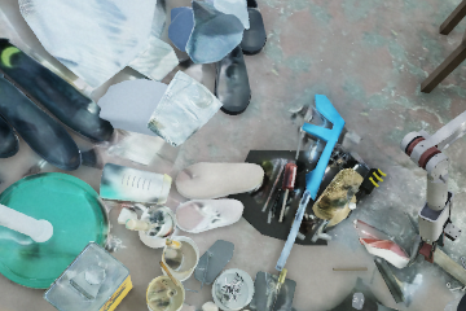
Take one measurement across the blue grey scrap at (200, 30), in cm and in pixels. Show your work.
True size ≈ 13.6 cm
Edges: (183, 51), (218, 10)
Size in pixels = √((218 - 183)² + (51 - 10)²) = 54 px
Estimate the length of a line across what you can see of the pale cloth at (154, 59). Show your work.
True size ≈ 7.6 cm
Edges: (144, 52), (170, 71)
Size in pixels = √((170 - 144)² + (71 - 52)²) = 32 px
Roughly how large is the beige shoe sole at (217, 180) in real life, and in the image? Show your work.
True size ≈ 19.5 cm
Edges: (176, 180), (261, 180)
Size in pixels = 261 - 176 = 85 px
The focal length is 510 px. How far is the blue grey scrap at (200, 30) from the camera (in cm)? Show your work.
Depth = focal length · true size / size in pixels = 510 · 13.6 / 54 = 128.4 cm
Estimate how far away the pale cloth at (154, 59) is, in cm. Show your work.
Depth = focal length · true size / size in pixels = 510 · 7.6 / 32 = 121.1 cm
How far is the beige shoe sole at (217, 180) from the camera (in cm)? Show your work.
Depth = focal length · true size / size in pixels = 510 · 19.5 / 85 = 117.0 cm
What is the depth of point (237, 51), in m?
1.251
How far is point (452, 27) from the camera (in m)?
1.431
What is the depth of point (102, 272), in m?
0.891
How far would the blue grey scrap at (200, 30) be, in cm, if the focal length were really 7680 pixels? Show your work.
Depth = focal length · true size / size in pixels = 7680 · 13.6 / 54 = 1934.2 cm
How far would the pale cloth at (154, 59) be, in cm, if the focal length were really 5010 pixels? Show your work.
Depth = focal length · true size / size in pixels = 5010 · 7.6 / 32 = 1189.9 cm
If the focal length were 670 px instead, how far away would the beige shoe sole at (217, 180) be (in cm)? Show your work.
Depth = focal length · true size / size in pixels = 670 · 19.5 / 85 = 153.7 cm
